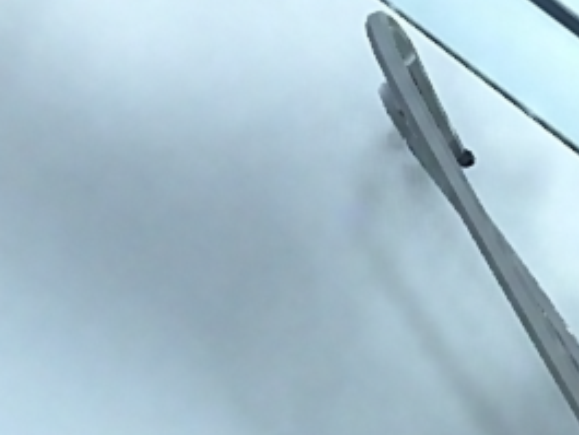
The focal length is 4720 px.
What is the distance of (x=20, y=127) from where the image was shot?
0.965m

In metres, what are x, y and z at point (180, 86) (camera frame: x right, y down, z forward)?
(-0.023, -0.027, 0.972)

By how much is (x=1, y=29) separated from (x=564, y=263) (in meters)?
0.131

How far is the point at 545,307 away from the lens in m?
0.897

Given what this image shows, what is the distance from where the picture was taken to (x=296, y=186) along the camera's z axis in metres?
0.954

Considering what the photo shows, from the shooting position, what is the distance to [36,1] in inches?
38.87

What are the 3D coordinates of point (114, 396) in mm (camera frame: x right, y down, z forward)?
(-34, 35, 920)

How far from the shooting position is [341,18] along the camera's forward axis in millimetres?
984

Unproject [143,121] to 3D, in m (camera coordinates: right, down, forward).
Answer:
(-0.030, -0.020, 0.966)

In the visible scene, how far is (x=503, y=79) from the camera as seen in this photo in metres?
1.112

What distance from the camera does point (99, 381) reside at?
92.2cm

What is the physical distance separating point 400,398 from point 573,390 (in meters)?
0.072

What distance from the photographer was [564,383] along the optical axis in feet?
2.805

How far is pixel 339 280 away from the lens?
939mm
